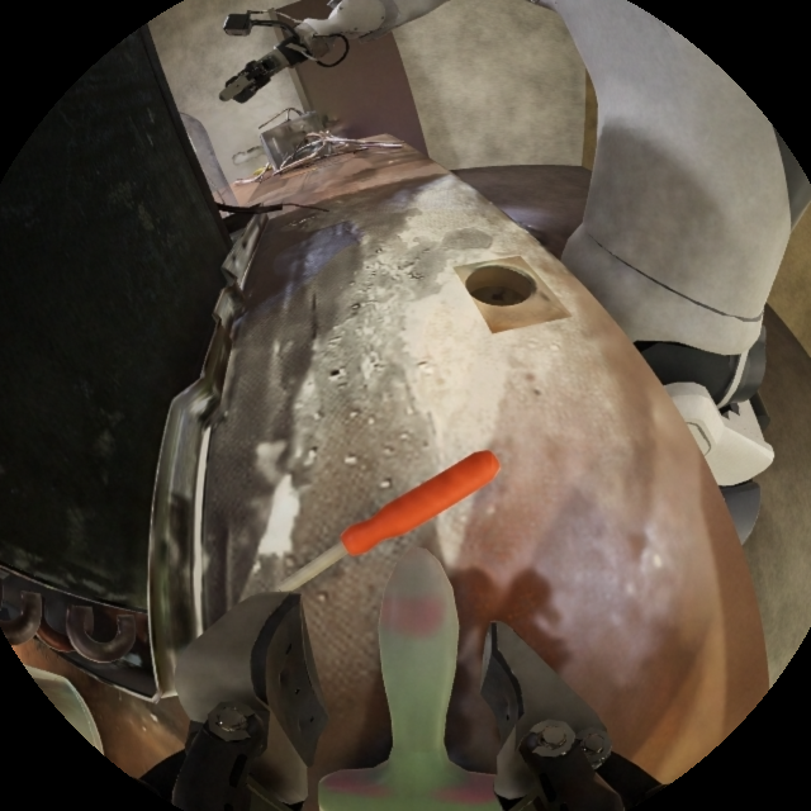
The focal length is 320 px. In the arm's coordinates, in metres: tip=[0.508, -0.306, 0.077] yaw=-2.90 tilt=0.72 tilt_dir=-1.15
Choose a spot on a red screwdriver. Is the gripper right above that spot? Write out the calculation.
Red screwdriver: pixel (416, 511)
Going straight down, the gripper lands at: (408, 624)
Gap right in the picture ≈ 0.003 m
Gap up in the picture ≈ 0.045 m
Picture right, in the arm's axes = (cos(yaw), sin(yaw)) = (cos(-2.90), sin(-2.90)) = (-0.971, -0.239)
Picture up, in the arm's axes = (-sin(yaw), cos(yaw)) = (0.239, -0.971)
Move = gap right × picture right + gap up × picture up = 0.003 × (-0.971, -0.239) + 0.045 × (0.239, -0.971) = (0.008, -0.044) m
New position = tip + move = (0.508, -0.306) + (0.008, -0.044) = (0.516, -0.350) m
Length of the move = √(0.008² + (-0.044)²) = 0.045 m
Lined up (within 0.02 m)? 0.045 ≥ 0.02, so no
